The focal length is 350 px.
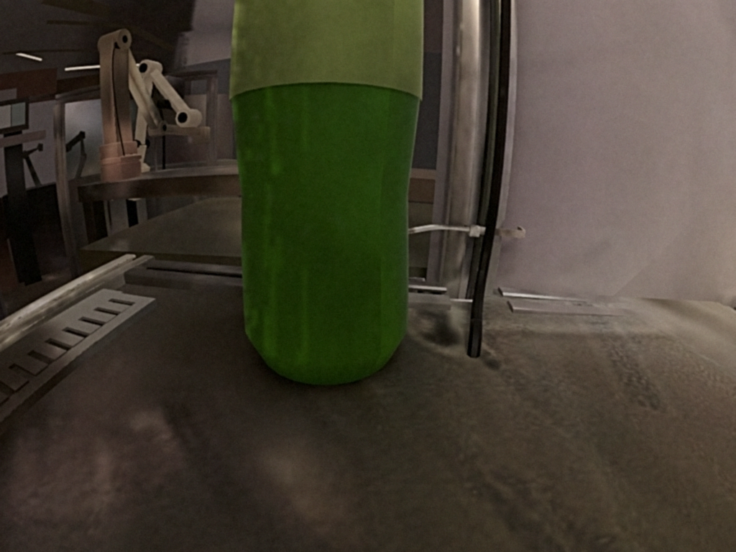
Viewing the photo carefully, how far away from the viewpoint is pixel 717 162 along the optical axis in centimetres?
14.0

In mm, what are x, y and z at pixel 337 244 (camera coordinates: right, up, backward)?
(-8, 8, -90)

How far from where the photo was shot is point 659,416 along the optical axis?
82mm

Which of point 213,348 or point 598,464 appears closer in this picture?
point 598,464

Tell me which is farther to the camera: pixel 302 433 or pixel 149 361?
pixel 149 361

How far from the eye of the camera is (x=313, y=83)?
0.239 feet

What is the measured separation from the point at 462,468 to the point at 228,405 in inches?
2.74

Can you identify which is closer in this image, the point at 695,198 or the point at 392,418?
the point at 392,418

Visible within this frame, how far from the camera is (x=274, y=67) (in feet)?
0.236

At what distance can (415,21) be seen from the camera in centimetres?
7.9

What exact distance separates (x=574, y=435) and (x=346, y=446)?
0.217 ft

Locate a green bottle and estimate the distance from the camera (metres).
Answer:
[318, 319], 0.095 metres

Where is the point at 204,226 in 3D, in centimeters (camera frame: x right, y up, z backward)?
(-14.7, 4.5, -28.9)

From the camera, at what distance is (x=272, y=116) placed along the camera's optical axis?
0.255 ft

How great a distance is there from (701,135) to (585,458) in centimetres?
21.8

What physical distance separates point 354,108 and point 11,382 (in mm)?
149

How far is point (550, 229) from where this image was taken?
174 millimetres

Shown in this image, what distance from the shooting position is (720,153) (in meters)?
0.137
